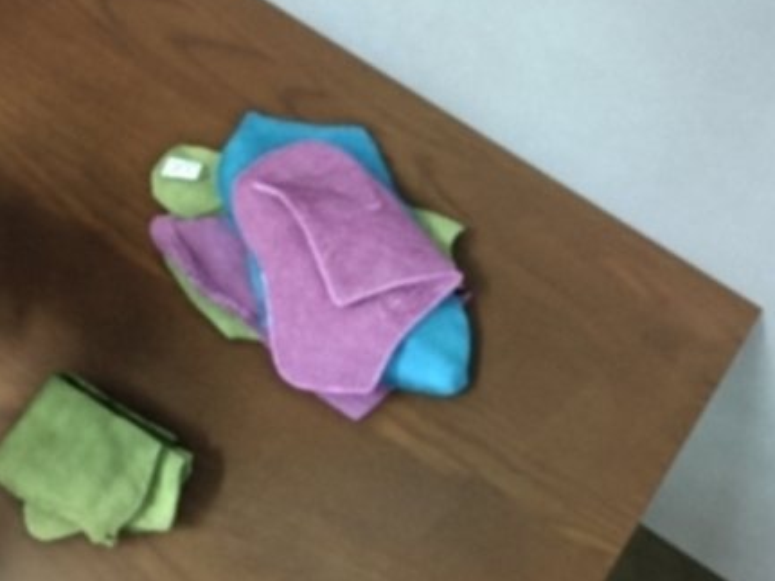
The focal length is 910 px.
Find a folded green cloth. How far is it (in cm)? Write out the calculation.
Location: (83, 473)
Opposite edges: (10, 428), (170, 527)
Apparent size = sqrt((170 - 10)**2 + (527 - 428)**2) = 188 px
Actual size ~ 17.6 cm
Depth = focal length * actual size / apparent size = 910 * 17.6 / 188 = 85.2 cm
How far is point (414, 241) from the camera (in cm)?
88.3
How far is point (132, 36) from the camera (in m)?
1.009
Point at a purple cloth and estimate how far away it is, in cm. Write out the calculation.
Location: (337, 268)
Opposite edges: (236, 178), (395, 347)
Apparent size = sqrt((395 - 236)**2 + (347 - 178)**2) = 232 px
Actual size ~ 22.5 cm
Depth = focal length * actual size / apparent size = 910 * 22.5 / 232 = 88.3 cm
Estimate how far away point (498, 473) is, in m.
0.888
